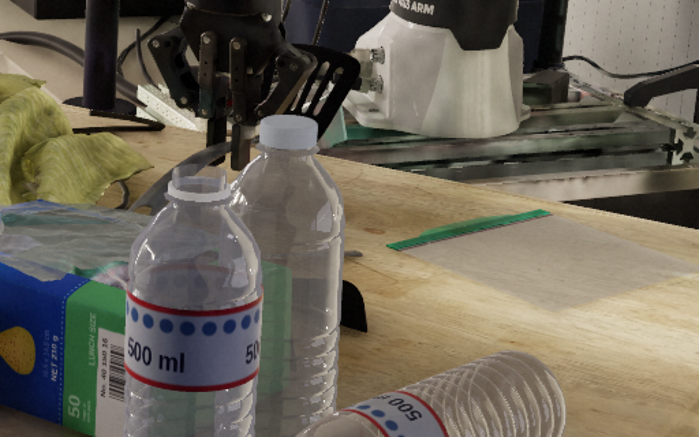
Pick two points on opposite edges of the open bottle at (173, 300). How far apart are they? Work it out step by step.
True span ≈ 6.3 cm
Edge pixels: (125, 299), (262, 303)
Span in pixels = √((262 − 125)² + (303 − 299)²) = 137 px
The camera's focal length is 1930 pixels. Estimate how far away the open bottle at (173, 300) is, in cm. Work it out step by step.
Distance = focal length × true span ÷ span in pixels = 1930 × 6.3 ÷ 137 = 88.8 cm
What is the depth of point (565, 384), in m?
1.183
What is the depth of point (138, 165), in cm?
149.9
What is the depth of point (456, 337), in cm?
124.8
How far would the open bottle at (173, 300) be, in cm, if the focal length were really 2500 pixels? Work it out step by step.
Distance = focal length × true span ÷ span in pixels = 2500 × 6.3 ÷ 137 = 115.0 cm
